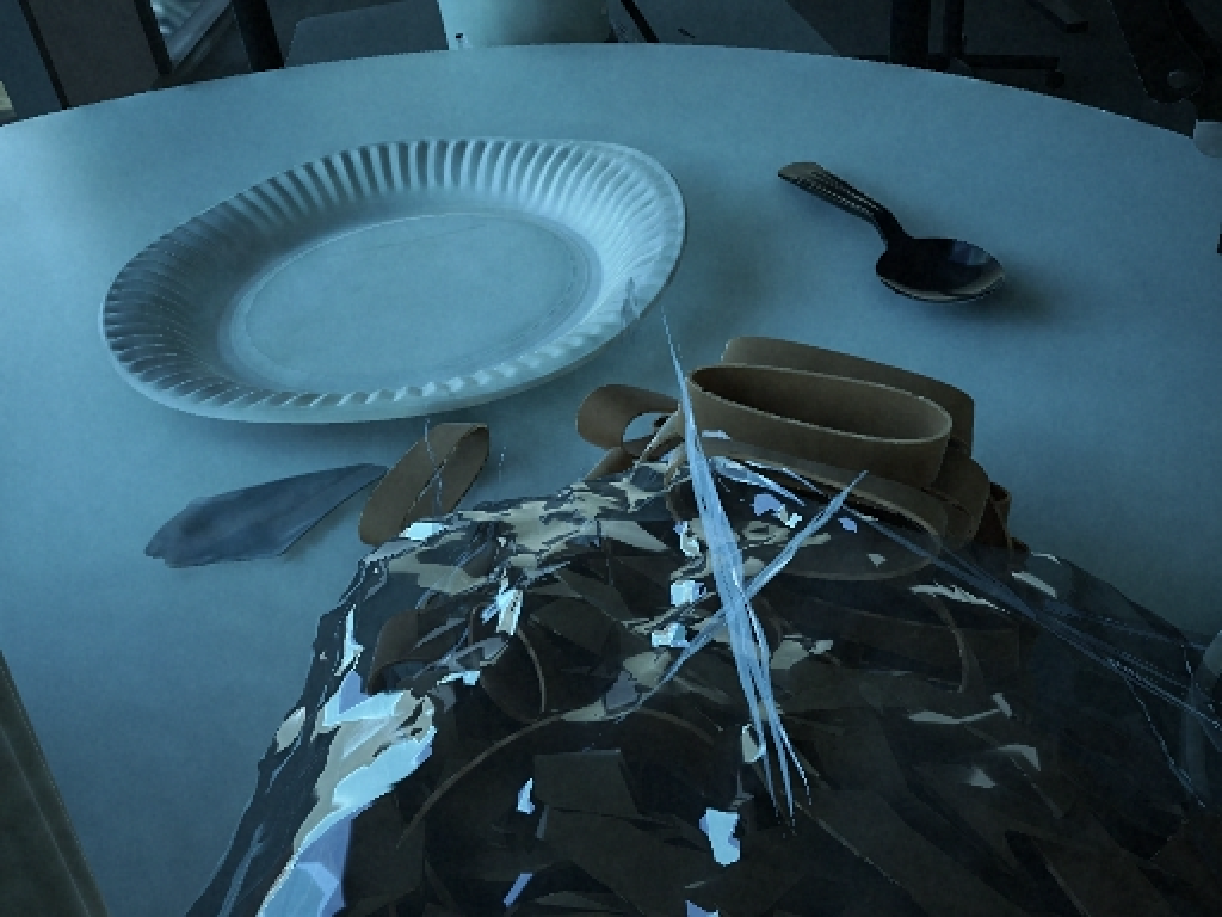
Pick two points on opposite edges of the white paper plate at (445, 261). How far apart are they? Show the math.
Actual size: about 21.6 cm
Edge pixels: (100, 311), (684, 246)
Apparent size = sqrt((684 - 100)^2 + (311 - 246)^2) = 588 px
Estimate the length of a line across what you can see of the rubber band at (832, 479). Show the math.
Actual size: about 4.5 cm
Edge pixels: (712, 437), (947, 519)
Apparent size = sqrt((947 - 712)^2 + (519 - 437)^2) = 249 px
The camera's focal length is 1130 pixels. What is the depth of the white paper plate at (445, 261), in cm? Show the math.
Depth = focal length * actual size / apparent size = 1130 * 21.6 / 588 = 41.5 cm
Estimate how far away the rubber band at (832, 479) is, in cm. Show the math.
Depth = focal length * actual size / apparent size = 1130 * 4.5 / 249 = 20.4 cm
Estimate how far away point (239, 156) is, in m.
0.591
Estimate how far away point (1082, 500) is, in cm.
30.8
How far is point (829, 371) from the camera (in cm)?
23.5
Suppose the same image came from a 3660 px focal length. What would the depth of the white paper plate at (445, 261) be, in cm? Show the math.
Depth = focal length * actual size / apparent size = 3660 * 21.6 / 588 = 134.4 cm
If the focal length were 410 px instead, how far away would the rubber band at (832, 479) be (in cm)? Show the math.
Depth = focal length * actual size / apparent size = 410 * 4.5 / 249 = 7.4 cm
